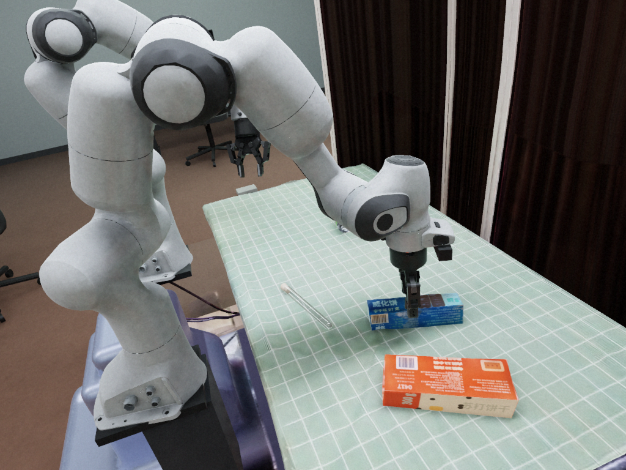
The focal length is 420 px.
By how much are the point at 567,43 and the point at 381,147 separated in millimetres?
834

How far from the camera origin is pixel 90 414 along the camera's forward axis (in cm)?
129.7

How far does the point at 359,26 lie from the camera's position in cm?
159.0

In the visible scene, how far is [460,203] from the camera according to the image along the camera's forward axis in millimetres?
1701

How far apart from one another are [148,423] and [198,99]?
2.042 ft

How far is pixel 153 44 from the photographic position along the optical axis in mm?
469

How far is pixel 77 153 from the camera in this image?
1.830 feet

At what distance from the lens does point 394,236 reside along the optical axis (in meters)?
0.805

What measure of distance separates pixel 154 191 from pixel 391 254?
658 millimetres

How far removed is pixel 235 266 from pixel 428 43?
1135 mm

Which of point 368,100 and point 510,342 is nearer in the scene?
point 510,342

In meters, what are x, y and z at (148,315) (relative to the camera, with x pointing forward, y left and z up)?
(0.727, 0.285, -0.139)

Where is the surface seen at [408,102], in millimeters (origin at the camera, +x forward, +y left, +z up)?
(1727, -392, 545)

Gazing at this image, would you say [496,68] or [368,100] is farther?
[368,100]

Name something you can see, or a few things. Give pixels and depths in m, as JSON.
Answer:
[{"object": "clear glass test tube", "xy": [307, 307], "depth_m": 1.009}, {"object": "blue cookie box", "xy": [430, 315], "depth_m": 0.913}, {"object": "orange food box", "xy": [459, 394], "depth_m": 0.714}]

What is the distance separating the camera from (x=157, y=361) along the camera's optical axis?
771mm

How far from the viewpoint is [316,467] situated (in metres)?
0.684

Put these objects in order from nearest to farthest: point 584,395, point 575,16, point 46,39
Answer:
point 584,395, point 46,39, point 575,16
